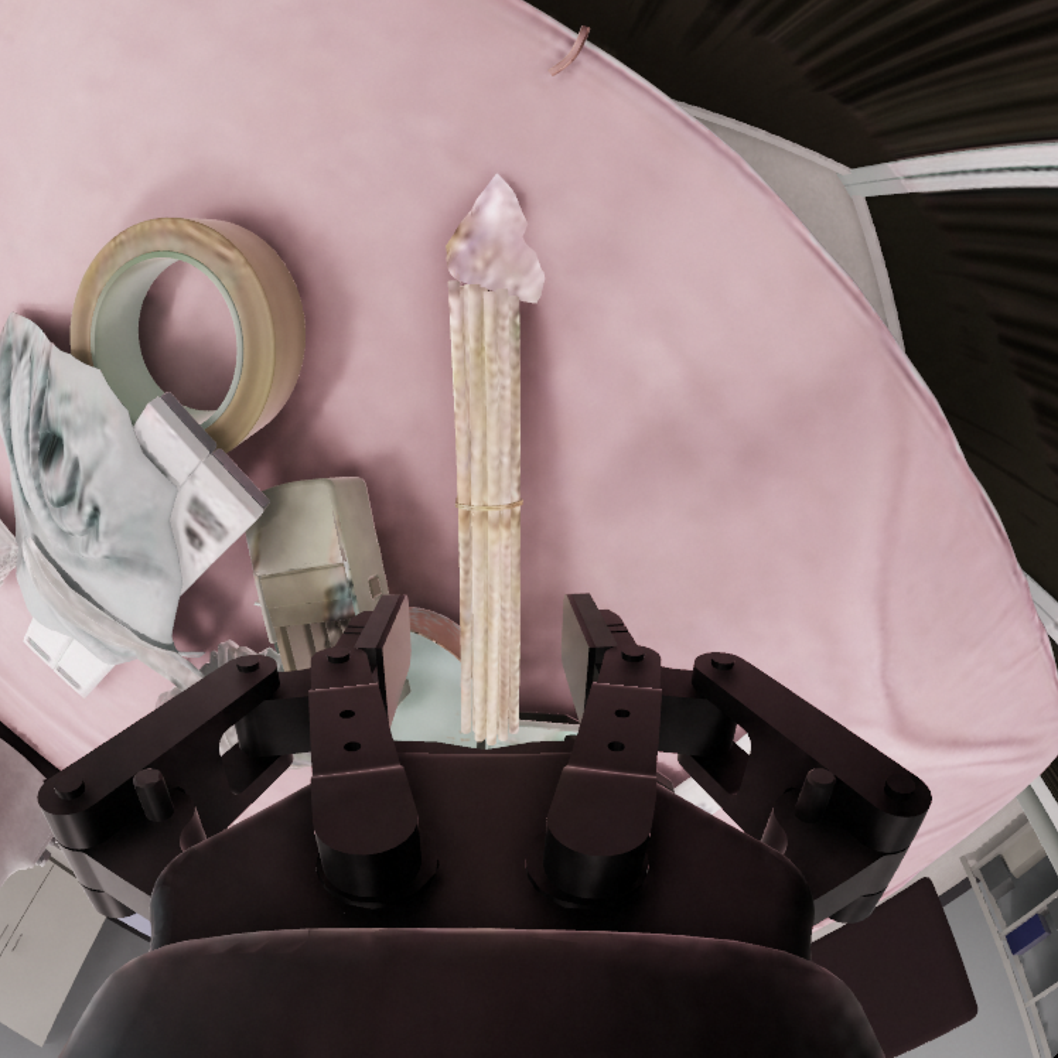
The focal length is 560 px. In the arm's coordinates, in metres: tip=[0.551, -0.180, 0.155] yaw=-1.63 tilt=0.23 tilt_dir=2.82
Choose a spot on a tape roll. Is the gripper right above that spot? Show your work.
Tape roll: pixel (258, 266)
Spot straight below the gripper: (497, 518)
Offset right in the picture ~ -0.089 m
Offset up in the picture ~ 0.102 m
Picture right, in the arm's axes = (cos(yaw), sin(yaw)) = (cos(-1.63), sin(-1.63)) = (-0.059, -0.998)
Picture up, in the arm's axes = (-sin(yaw), cos(yaw)) = (0.998, -0.059)
Move = offset right * picture right + offset up * picture up = -0.089 * (-0.059, -0.998) + 0.102 * (0.998, -0.059) = (0.107, 0.083) m
New position = tip + move = (0.551, -0.180) + (0.107, 0.083) = (0.658, -0.097) m
Length of the move = sqrt(0.107**2 + 0.083**2) = 0.135 m
Lined up (within 0.02 m)? 0.135 >= 0.02, so no
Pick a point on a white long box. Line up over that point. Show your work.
White long box: pixel (202, 481)
Spot straight below the gripper: (497, 518)
Offset right in the picture ~ -0.116 m
Offset up in the picture ~ 0.021 m
Picture right, in the arm's axes = (cos(yaw), sin(yaw)) = (cos(-1.63), sin(-1.63)) = (-0.059, -0.998)
Picture up, in the arm's axes = (-sin(yaw), cos(yaw)) = (0.998, -0.059)
Move = offset right * picture right + offset up * picture up = -0.116 * (-0.059, -0.998) + 0.021 * (0.998, -0.059) = (0.028, 0.115) m
New position = tip + move = (0.551, -0.180) + (0.028, 0.115) = (0.579, -0.065) m
Length of the move = sqrt(0.028**2 + 0.115**2) = 0.118 m
Already lined up (within 0.02 m)? 0.118 >= 0.02, so no
